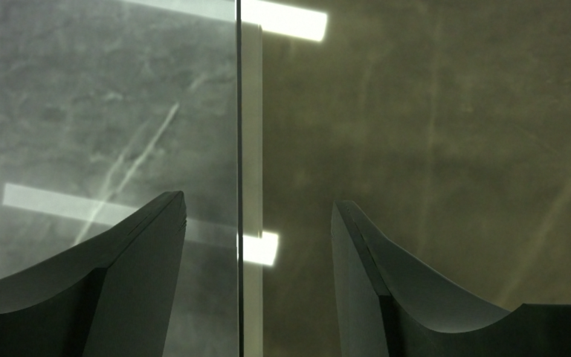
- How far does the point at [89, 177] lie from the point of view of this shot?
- 18.0 centimetres
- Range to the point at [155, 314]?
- 12.7 centimetres
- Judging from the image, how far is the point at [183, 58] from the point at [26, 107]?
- 5.5 centimetres
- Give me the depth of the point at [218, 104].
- 17.7 centimetres
